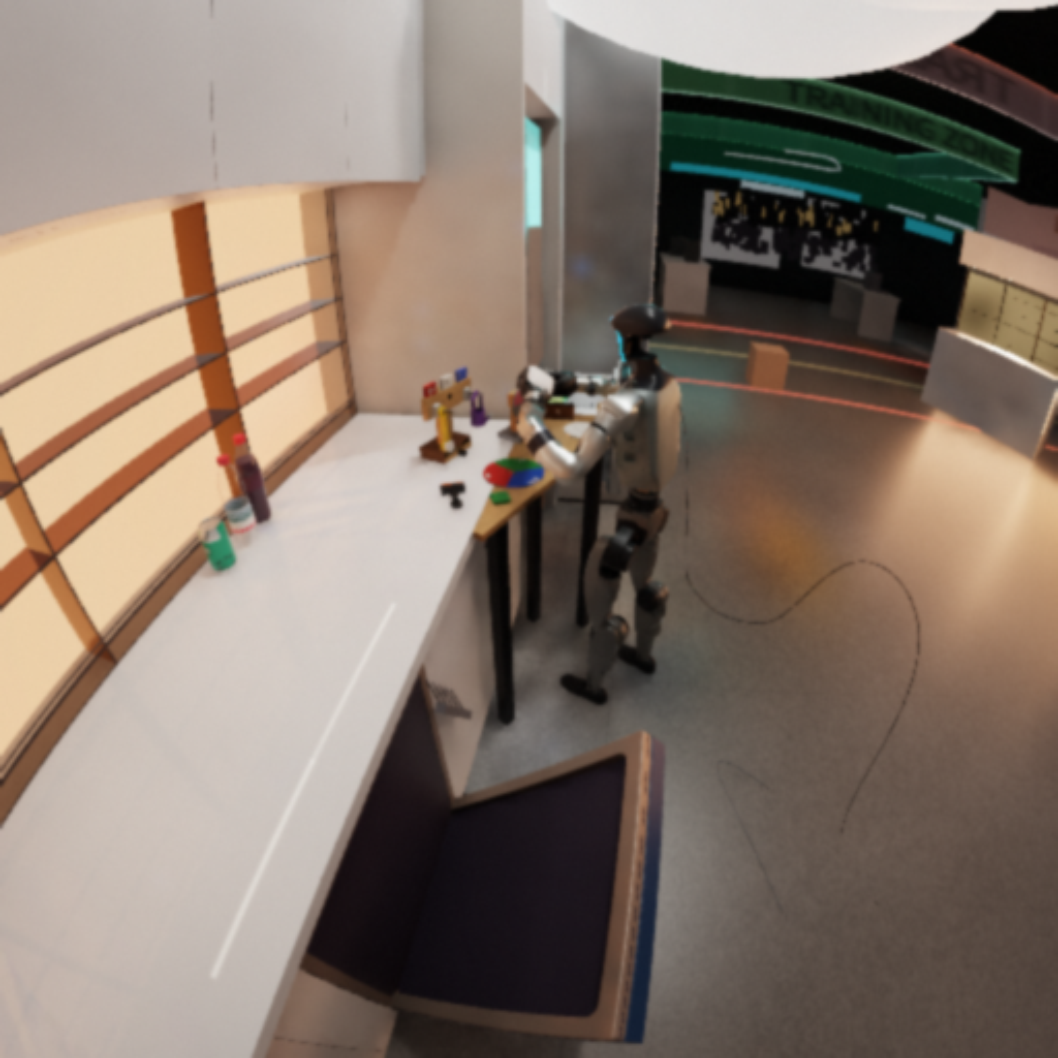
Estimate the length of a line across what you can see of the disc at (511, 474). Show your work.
Real span: about 15.9 cm
Edges: (483, 474), (543, 474)
Span in pixels = 543 - 483 = 60 px
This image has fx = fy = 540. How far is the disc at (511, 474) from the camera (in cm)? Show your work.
Distance from the camera = focal length * real span / span in pixels = 540 * 15.9 / 60 = 143.1 cm
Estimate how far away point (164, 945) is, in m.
0.440
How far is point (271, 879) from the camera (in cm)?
55.5
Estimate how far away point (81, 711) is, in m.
0.731
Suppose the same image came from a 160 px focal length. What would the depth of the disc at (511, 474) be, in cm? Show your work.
Distance from the camera = focal length * real span / span in pixels = 160 * 15.9 / 60 = 42.4 cm
